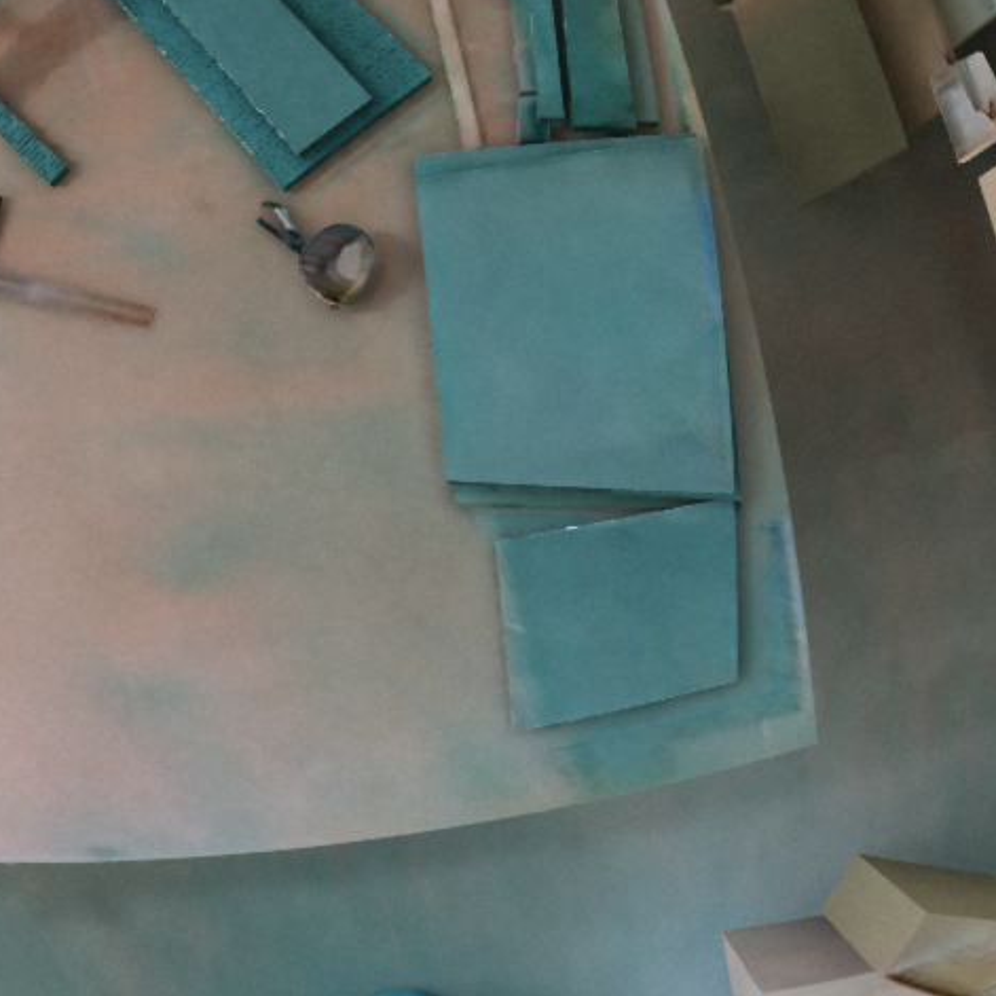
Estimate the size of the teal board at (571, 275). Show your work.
Actual size ≈ 34.7 cm
Endpoints: (560, 156), (592, 488)
Size in the image = √((592 − 560)² + (488 − 156)²) = 334 px
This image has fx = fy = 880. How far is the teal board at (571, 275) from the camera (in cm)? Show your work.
Depth = focal length × actual size ÷ size in the image = 880 × 34.7 ÷ 334 = 91.4 cm
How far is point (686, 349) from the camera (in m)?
0.87
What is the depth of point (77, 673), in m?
0.91
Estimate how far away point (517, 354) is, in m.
0.88
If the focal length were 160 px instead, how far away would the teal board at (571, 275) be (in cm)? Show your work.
Depth = focal length × actual size ÷ size in the image = 160 × 34.7 ÷ 334 = 16.6 cm
